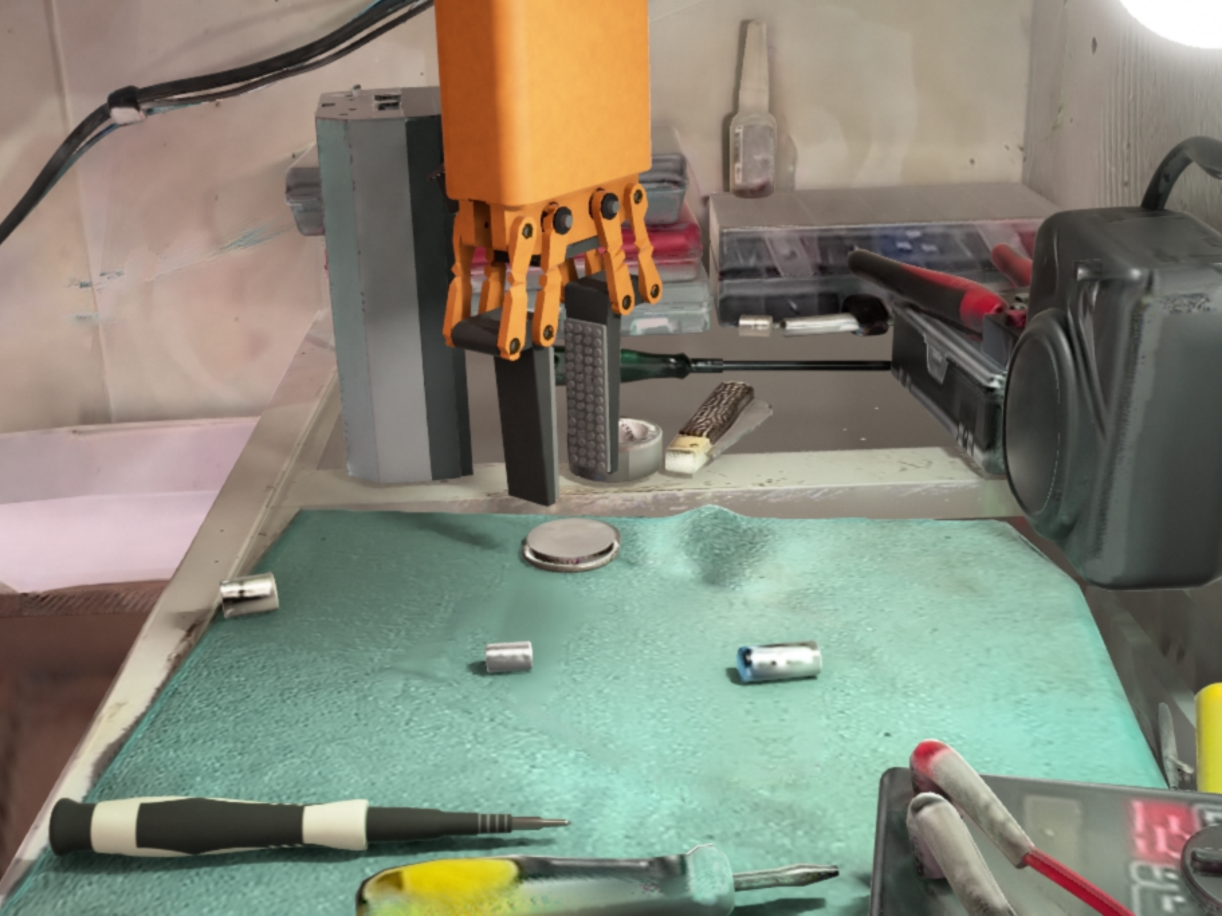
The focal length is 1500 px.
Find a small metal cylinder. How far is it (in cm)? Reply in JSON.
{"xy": [782, 659], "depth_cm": 50.5}
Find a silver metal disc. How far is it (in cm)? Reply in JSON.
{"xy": [592, 545], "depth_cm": 61.0}
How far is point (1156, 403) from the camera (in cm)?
53.1
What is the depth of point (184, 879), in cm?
42.3
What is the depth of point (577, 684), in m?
0.514
